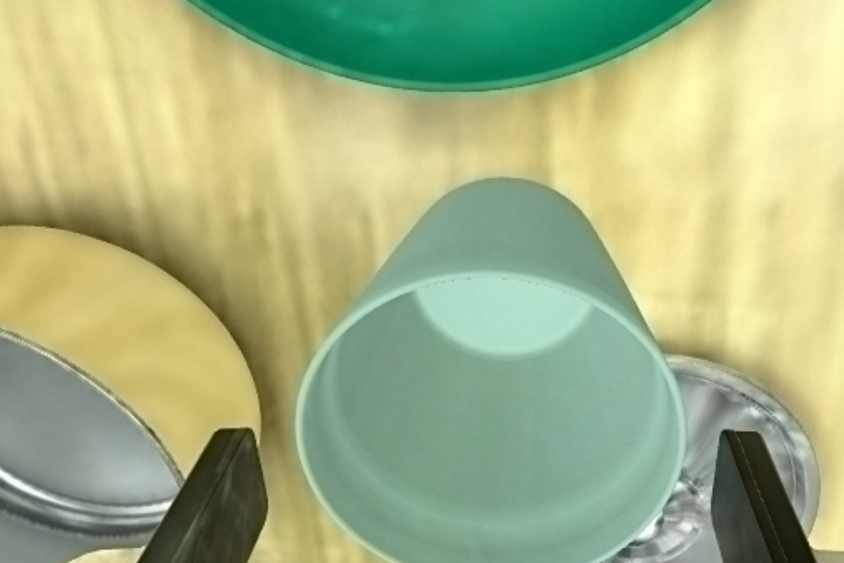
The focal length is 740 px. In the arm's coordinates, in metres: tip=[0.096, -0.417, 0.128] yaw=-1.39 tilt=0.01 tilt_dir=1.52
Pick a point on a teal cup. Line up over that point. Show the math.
Teal cup: at (550, 470)
Where the gripper would land: (503, 281)
Gap right in the image ≈ 0.012 m
Gap up in the image ≈ -0.029 m
Image right, in the arm's axes = (cos(yaw), sin(yaw)) = (cos(-1.39), sin(-1.39)) = (0.180, -0.984)
Image up, in the arm's axes = (-sin(yaw), cos(yaw)) = (0.984, 0.180)
Move = gap right × image right + gap up × image up = 0.012 × (0.180, -0.984) + (-0.029) × (0.984, 0.180) = (-0.026, -0.017) m
New position = tip + move = (0.096, -0.417) + (-0.026, -0.017) = (0.070, -0.434) m
Distance to move = √((-0.026)² + (-0.017)²) = 0.031 m
Already lined up (within 0.02 m)? 0.031 ≥ 0.02, so no
